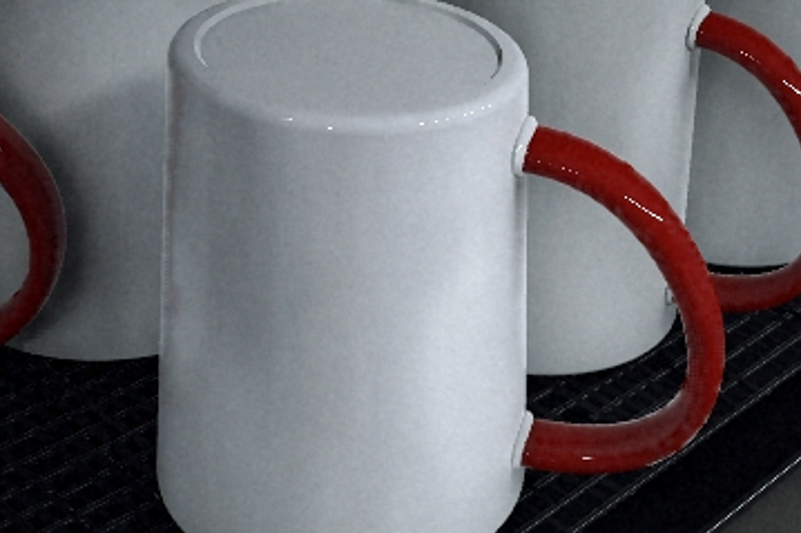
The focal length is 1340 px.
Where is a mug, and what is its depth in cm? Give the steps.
Position in the image: (275, 393)
Endpoints: (161, 294), (715, 294)
Apparent span = 715 - 161 = 554 px
True span: about 11.2 cm
Depth = focal length * true span / apparent span = 1340 * 11.2 / 554 = 27.1 cm
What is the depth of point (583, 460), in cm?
30.0
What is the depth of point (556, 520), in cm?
31.4
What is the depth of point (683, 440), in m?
0.291
